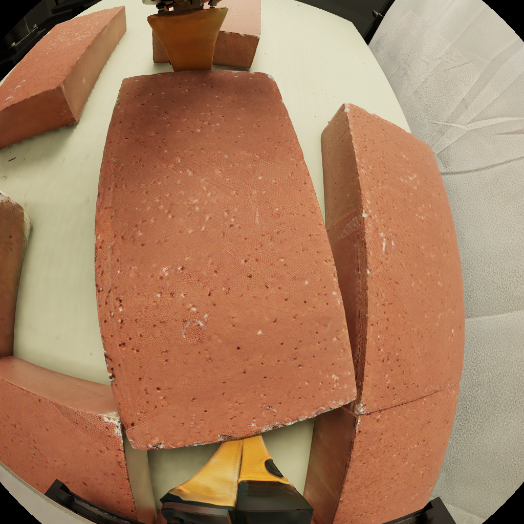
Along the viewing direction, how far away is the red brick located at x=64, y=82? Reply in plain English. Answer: The camera sees the red brick located at x=64, y=82 at a depth of 0.106 m.
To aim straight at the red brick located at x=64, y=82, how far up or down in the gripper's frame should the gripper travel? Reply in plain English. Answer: In the wrist camera image, the vertical offset of the red brick located at x=64, y=82 from the gripper's pointing line is 0.247 m up.
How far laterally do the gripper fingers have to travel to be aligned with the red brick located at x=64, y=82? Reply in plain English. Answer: The arm's lateral step to align the jaws with the red brick located at x=64, y=82 is 0.159 m to the left.
